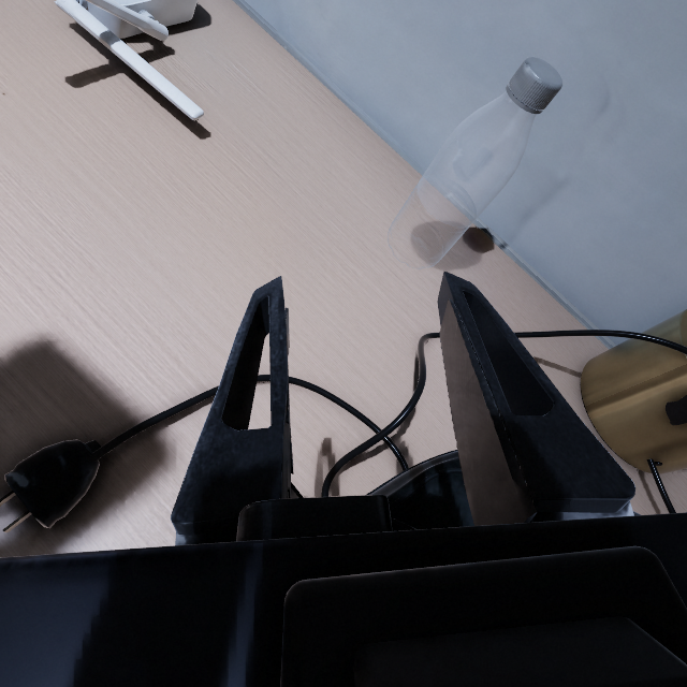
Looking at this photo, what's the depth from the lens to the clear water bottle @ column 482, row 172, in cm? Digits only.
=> 31.7
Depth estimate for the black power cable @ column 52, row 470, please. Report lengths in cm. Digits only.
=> 22.9
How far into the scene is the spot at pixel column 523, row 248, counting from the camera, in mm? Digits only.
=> 473
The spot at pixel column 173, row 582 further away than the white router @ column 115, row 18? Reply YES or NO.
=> NO
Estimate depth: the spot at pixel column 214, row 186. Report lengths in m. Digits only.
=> 0.380
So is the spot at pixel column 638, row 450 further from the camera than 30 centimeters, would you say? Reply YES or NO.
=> YES
